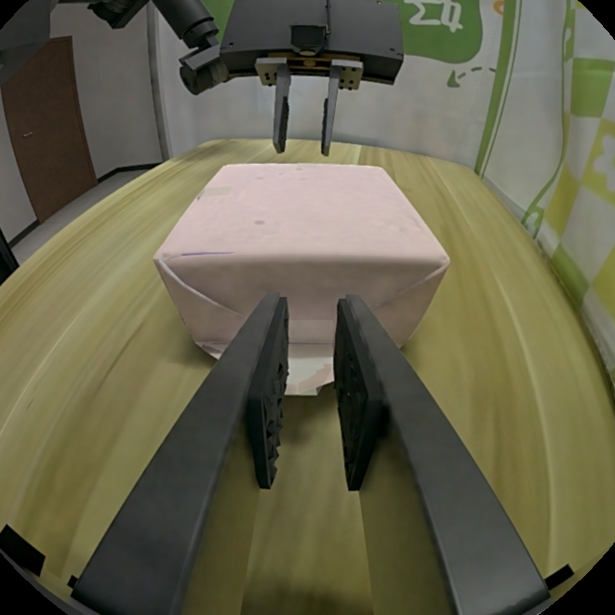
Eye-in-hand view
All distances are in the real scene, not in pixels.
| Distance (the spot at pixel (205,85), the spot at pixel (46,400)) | 48.3 cm |
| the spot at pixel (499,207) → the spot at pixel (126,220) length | 49.4 cm |
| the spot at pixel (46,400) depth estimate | 10.6 cm |
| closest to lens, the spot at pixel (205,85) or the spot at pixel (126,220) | The spot at pixel (126,220) |
